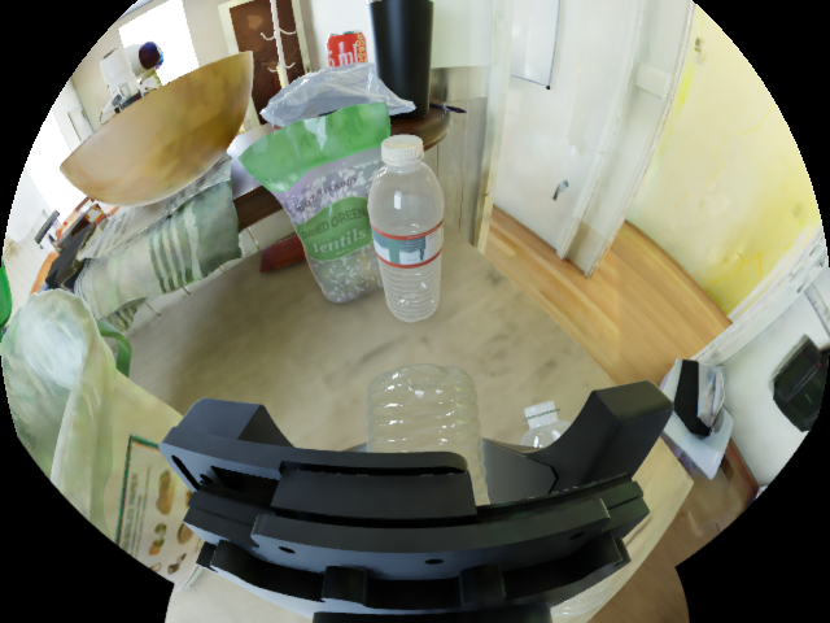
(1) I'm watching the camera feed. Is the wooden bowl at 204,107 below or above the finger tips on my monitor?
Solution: above
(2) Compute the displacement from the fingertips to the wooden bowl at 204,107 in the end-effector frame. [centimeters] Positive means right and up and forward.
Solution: [-20.0, +23.9, +12.3]
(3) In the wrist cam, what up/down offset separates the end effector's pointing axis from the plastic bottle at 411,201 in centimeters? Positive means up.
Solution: +12.5
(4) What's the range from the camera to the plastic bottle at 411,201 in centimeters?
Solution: 19.0
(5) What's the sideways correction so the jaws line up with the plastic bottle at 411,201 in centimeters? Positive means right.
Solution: -0.6
